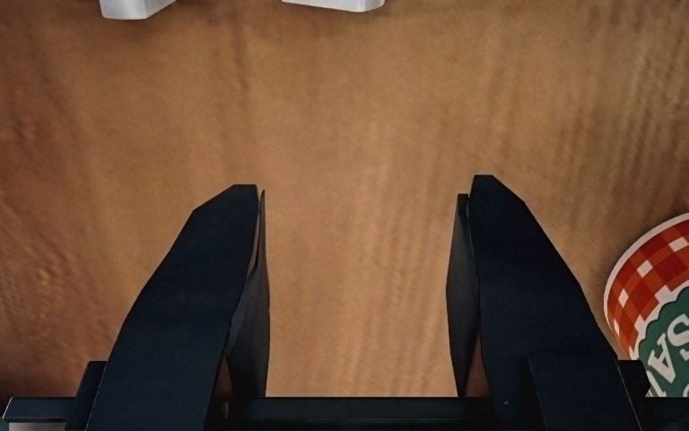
Checking: how far is the spot at (x=30, y=0) from my camera right now?
181 millimeters
Checking: how far is the spot at (x=198, y=162) from my camera right now?
206 millimeters
Checking: how far is the spot at (x=414, y=243) from my camera right now?
221 millimeters
Checking: how far is the spot at (x=669, y=67) from my camera right now?
192 millimeters
Checking: how far is the spot at (x=523, y=381) from my camera right now?
87 millimeters
Checking: how far is the spot at (x=497, y=199) from my camera right now?
114 millimeters
Measure the straight-line distance from the spot at (x=669, y=67) to the spot at (x=497, y=199).
112 millimeters
